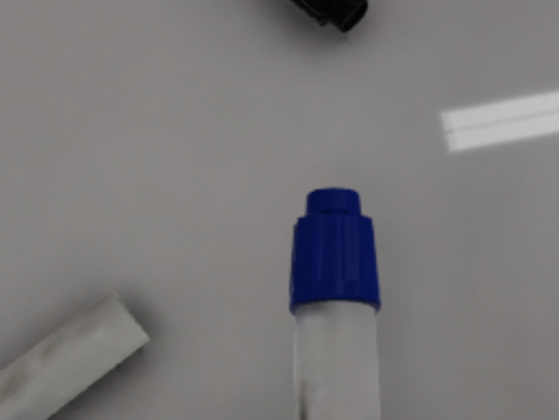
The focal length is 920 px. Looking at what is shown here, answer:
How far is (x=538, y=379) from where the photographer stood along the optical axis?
267 mm

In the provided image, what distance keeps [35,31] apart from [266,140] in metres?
0.085

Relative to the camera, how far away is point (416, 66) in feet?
0.980

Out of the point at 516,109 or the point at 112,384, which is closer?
the point at 112,384

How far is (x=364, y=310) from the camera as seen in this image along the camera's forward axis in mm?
197

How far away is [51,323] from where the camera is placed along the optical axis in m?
0.277

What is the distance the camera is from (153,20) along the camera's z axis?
1.007 ft

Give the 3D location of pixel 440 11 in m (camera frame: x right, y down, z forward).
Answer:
(0.053, -0.065, 0.304)

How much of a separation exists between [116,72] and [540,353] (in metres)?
0.160

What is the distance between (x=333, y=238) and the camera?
20.0 cm

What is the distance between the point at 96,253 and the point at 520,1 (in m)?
0.160

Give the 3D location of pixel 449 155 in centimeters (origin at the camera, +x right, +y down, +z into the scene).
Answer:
(5.3, -1.7, 28.9)

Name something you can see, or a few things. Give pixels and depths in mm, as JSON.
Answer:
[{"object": "red-capped marker", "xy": [5, 414], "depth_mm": 249}]

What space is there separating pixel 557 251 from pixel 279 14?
118 millimetres

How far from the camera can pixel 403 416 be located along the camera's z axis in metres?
0.265

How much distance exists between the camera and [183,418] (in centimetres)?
26.7
